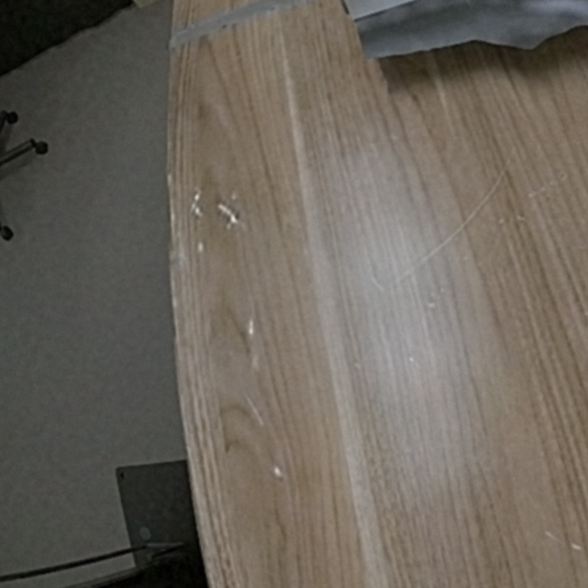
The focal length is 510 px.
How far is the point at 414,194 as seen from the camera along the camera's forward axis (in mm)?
302

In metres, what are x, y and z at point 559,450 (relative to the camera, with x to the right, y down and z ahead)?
(0.139, 0.092, 0.243)

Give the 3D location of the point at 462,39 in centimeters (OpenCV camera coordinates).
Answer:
(10.3, -15.3, 26.8)

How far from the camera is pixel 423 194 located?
30.0cm

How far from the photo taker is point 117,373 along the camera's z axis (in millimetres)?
1447

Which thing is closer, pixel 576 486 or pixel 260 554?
pixel 576 486

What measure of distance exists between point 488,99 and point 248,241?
0.187 m

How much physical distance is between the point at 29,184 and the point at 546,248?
1.993 m

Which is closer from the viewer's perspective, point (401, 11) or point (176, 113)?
point (401, 11)

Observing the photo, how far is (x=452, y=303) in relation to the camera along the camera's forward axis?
281 millimetres

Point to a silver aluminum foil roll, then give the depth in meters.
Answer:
(407, 4), 0.296 meters

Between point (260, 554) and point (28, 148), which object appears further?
point (28, 148)

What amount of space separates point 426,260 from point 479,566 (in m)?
0.184

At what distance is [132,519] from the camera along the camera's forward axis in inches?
37.26

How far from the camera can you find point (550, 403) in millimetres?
249

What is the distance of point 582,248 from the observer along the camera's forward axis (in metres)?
0.256

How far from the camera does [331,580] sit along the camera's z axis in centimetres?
27.5

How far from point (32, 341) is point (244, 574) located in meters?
1.582
